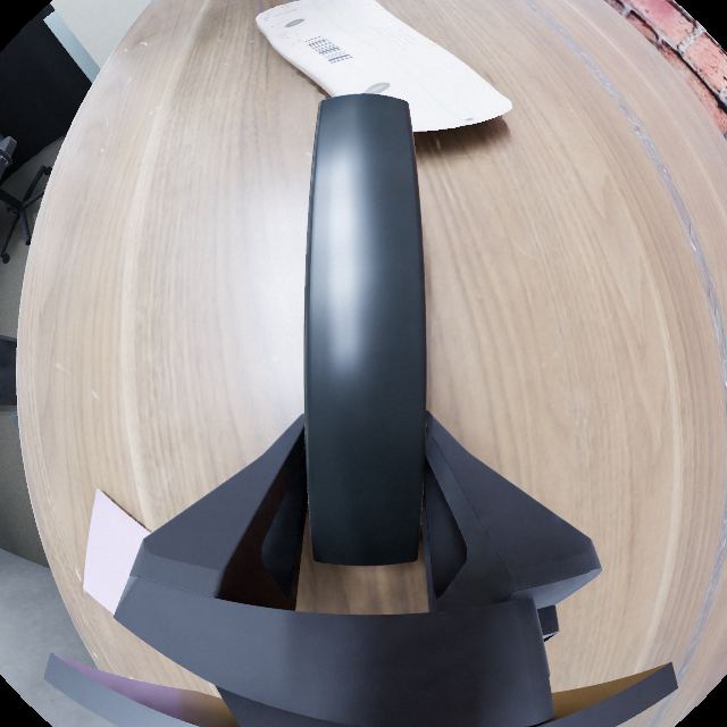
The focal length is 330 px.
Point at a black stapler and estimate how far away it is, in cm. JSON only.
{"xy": [356, 423], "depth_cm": 7.7}
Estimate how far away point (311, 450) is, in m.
0.078
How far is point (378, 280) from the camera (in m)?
0.075
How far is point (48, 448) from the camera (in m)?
0.122
